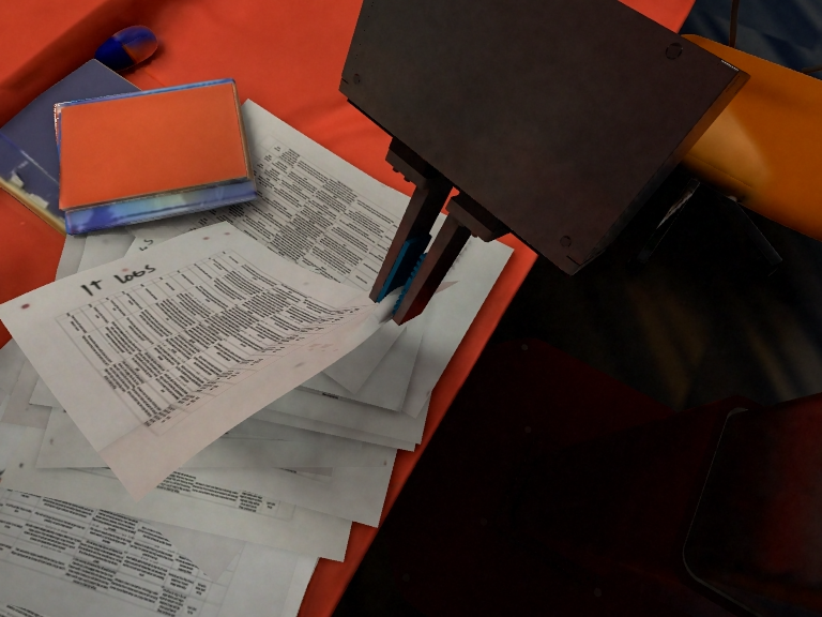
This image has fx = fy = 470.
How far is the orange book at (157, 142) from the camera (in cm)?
49.8
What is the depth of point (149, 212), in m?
0.50
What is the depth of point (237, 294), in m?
0.42
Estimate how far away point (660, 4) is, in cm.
67.5
